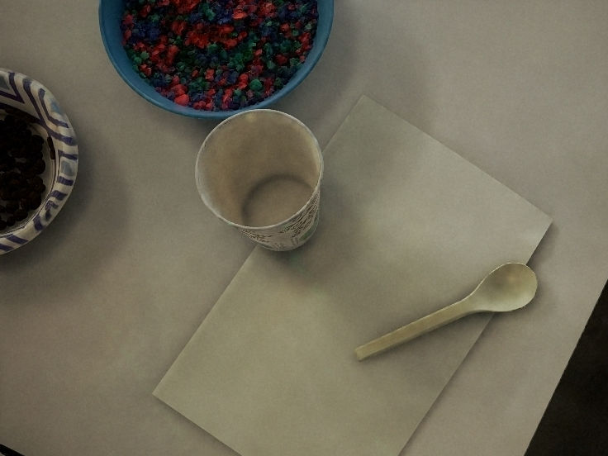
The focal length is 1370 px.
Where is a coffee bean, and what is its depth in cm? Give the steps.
Pixel: (30, 201)
Endpoints: (5, 222), (44, 184)
Span in pixels = √((44 − 5)² + (222 − 184)²) = 54 px
Physical span ≈ 4.1 cm
Depth = focal length × physical span ÷ span in pixels = 1370 × 4.1 ÷ 54 = 104.0 cm
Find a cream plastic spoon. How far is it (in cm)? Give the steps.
Pixel: (516, 279)
Endpoints: (361, 361), (535, 274)
Span in pixels = √((535 − 361)² + (361 − 274)²) = 195 px
Physical span ≈ 14.6 cm
Depth = focal length × physical span ÷ span in pixels = 1370 × 14.6 ÷ 195 = 102.6 cm
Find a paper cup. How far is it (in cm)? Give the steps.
Pixel: (253, 160)
Endpoints: (207, 137), (319, 207)
Span in pixels = √((319 − 207)² + (207 − 137)²) = 132 px
Physical span ≈ 9.4 cm
Depth = focal length × physical span ÷ span in pixels = 1370 × 9.4 ÷ 132 = 97.6 cm
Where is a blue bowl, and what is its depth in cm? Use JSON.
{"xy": [118, 54], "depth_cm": 102.3}
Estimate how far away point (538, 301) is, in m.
1.041
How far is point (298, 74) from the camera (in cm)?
102.9
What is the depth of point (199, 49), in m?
1.046
